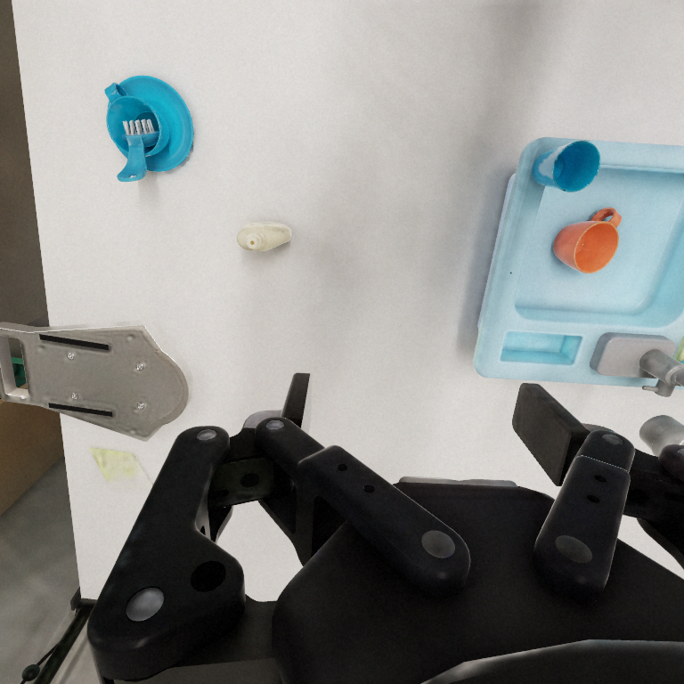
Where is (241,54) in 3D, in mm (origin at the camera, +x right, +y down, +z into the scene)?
(-112, -322, 431)

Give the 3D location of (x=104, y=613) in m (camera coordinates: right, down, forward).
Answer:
(-0.037, 0.043, 0.061)

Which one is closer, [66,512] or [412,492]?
[412,492]

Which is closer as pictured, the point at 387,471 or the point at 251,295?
the point at 251,295

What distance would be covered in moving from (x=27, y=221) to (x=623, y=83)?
1420 mm

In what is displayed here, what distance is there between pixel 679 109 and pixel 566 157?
0.722 feet

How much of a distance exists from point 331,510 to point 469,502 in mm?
33

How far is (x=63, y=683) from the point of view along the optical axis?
71.9 cm

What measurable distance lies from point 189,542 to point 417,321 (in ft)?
1.652

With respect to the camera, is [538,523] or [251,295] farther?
[251,295]

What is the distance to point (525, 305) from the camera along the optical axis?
0.498 metres

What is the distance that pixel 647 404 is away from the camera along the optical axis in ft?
1.994

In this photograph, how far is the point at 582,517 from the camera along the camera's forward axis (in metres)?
0.079

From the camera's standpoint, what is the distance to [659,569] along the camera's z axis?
0.246 feet

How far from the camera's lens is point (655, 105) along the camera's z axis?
1.480ft

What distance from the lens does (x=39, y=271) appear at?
118.2 cm

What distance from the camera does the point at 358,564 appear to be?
0.073 m

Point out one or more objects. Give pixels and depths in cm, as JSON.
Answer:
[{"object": "orange cup", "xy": [592, 242], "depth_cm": 46.5}, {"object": "grey toy faucet", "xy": [626, 346], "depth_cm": 44.4}, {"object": "yellow sticky note", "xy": [112, 463], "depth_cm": 64.7}, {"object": "blue cup", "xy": [561, 168], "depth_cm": 38.2}, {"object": "blue brush", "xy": [136, 143], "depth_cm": 42.4}]
